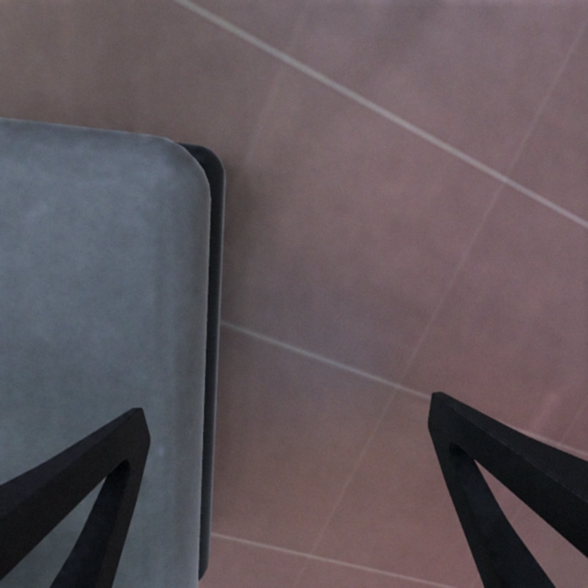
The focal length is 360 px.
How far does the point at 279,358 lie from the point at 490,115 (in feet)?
1.29

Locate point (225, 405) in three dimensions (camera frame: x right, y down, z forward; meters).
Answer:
(-0.090, 0.146, 0.470)

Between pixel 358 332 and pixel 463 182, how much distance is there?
0.23 meters

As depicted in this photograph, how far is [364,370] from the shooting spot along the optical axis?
1.597 ft

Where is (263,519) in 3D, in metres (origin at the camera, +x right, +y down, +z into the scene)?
(-0.045, 0.328, 0.521)

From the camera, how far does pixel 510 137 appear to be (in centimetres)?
43.9

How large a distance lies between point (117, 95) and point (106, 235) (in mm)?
232

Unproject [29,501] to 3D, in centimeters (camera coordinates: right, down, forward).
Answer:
(-4.7, 3.7, 6.4)

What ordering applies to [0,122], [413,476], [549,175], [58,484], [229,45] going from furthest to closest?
[413,476], [549,175], [229,45], [0,122], [58,484]

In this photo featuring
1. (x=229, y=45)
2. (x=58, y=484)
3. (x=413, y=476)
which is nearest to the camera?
(x=58, y=484)

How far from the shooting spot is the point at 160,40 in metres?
0.36

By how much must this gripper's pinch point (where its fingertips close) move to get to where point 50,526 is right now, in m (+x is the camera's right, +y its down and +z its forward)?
(-0.045, 0.006, -0.045)

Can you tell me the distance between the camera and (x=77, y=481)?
0.253 feet

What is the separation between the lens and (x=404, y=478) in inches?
21.22

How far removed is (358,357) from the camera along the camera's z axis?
1.578 ft

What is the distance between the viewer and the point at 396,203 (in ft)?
1.44

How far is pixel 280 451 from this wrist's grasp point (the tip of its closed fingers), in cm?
42.5

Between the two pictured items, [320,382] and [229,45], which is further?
[320,382]

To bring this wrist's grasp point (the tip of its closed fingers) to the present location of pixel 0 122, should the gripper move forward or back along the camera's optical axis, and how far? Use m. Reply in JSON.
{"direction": "forward", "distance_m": 0.107}

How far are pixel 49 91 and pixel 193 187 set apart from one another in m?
0.25

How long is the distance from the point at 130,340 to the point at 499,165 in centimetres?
46.0

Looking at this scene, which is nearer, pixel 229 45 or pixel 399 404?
pixel 229 45

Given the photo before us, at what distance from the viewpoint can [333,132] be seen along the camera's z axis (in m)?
0.41

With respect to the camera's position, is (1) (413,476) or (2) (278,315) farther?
(1) (413,476)

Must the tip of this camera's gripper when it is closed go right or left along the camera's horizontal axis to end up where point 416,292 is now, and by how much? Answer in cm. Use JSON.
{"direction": "right", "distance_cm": 16.2}

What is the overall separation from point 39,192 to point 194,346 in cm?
13.9

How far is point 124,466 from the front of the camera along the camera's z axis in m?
0.10
